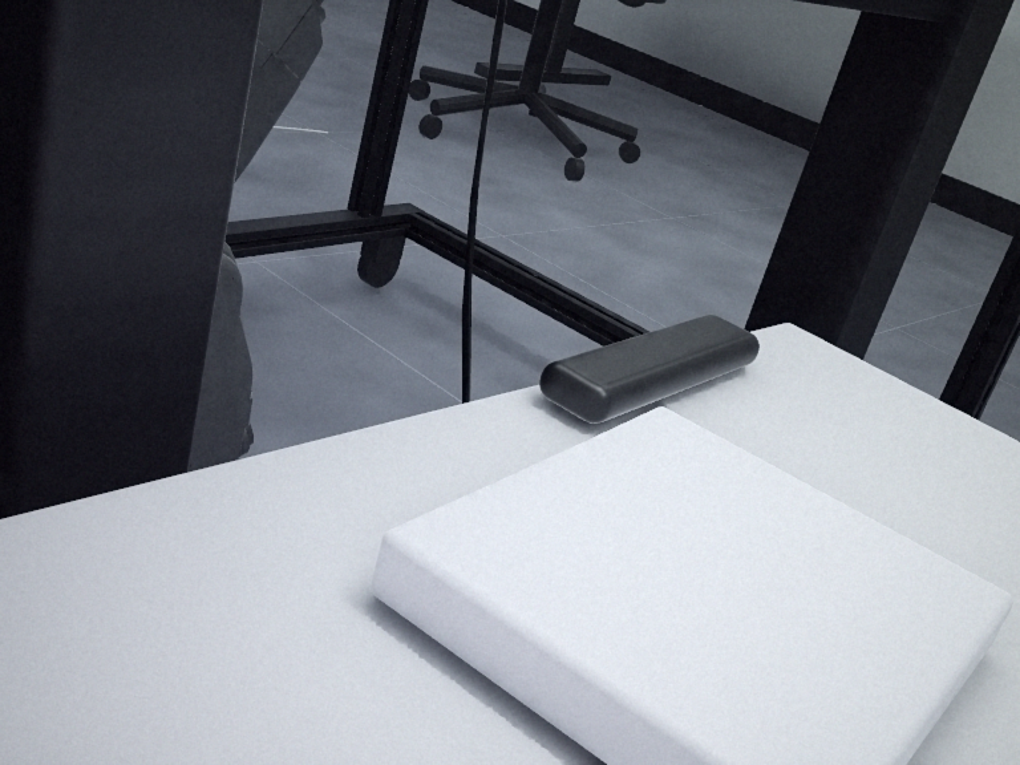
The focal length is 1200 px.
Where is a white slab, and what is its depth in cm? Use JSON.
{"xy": [769, 600], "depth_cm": 18.6}
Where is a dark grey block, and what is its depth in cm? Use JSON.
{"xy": [618, 384], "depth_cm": 25.3}
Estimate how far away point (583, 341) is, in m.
2.002
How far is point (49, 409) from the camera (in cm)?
21.6
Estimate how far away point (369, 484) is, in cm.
21.1
